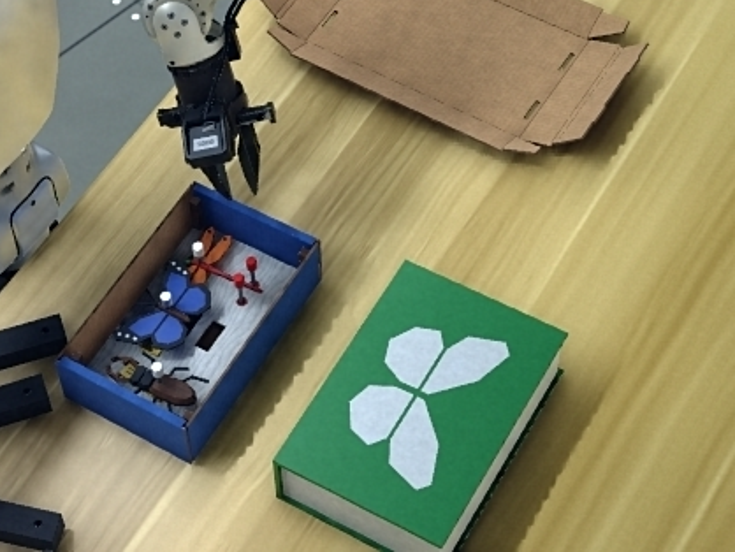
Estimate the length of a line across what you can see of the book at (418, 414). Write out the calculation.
Physical size ≈ 22.7 cm
Edge pixels: (349, 534), (487, 297)
Size in the image = √((487 - 349)² + (534 - 297)²) = 274 px
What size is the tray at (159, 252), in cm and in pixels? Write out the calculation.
Physical size ≈ 22.3 cm
Edge pixels: (115, 423), (263, 213)
Size in the image = √((263 - 115)² + (423 - 213)²) = 257 px
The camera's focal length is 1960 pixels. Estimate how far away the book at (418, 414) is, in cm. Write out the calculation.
Distance from the camera = focal length × physical size / size in the image = 1960 × 22.7 / 274 = 162.4 cm
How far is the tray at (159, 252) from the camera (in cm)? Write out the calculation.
Distance from the camera = focal length × physical size / size in the image = 1960 × 22.3 / 257 = 170.1 cm
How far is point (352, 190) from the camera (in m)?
1.782
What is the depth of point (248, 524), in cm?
158.5
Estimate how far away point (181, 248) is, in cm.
174.0
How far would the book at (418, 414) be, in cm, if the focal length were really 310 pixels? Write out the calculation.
Distance from the camera = focal length × physical size / size in the image = 310 × 22.7 / 274 = 25.7 cm
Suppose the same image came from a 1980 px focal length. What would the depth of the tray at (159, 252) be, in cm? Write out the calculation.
Distance from the camera = focal length × physical size / size in the image = 1980 × 22.3 / 257 = 171.8 cm
